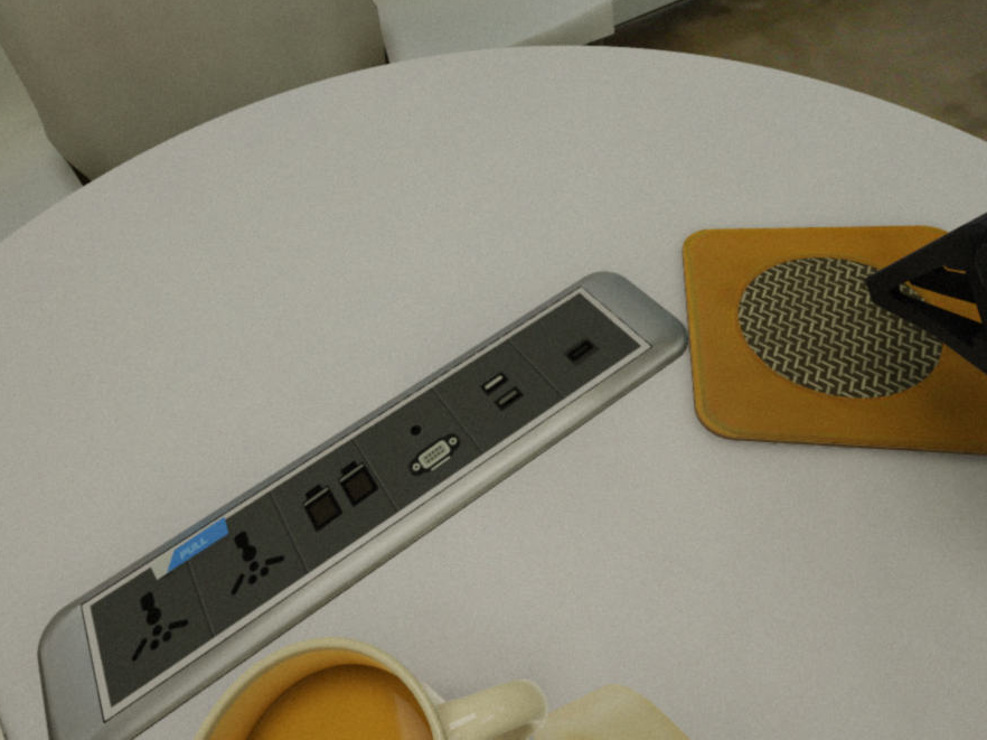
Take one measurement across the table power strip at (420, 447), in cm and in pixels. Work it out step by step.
Actual size ≈ 37.9 cm
Endpoints: (44, 710), (643, 292)
Apparent size = √((643 − 44)² + (710 − 292)²) = 730 px
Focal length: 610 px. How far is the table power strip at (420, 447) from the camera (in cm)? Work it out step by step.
Distance from the camera = focal length × actual size ÷ apparent size = 610 × 37.9 ÷ 730 = 31.7 cm
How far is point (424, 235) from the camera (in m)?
0.446
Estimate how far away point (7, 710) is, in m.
0.294
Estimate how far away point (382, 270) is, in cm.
43.2
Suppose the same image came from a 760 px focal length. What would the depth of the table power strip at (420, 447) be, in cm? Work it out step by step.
Distance from the camera = focal length × actual size ÷ apparent size = 760 × 37.9 ÷ 730 = 39.5 cm
